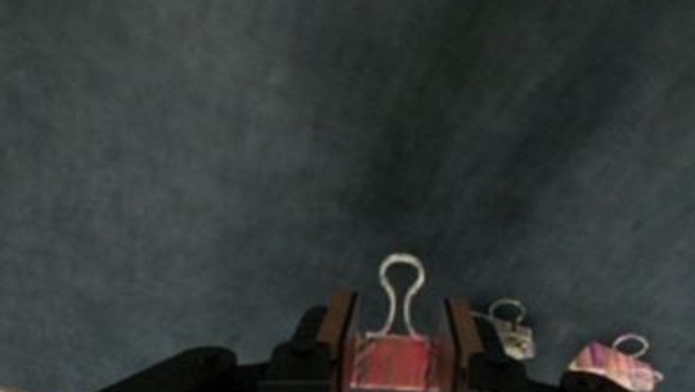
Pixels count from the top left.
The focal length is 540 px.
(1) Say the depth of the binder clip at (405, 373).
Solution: 14.9 cm
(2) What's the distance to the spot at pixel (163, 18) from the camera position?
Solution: 14.7 cm
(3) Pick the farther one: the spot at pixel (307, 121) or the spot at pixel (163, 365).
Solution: the spot at pixel (307, 121)
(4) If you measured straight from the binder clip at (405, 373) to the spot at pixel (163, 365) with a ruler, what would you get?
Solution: 7.0 cm
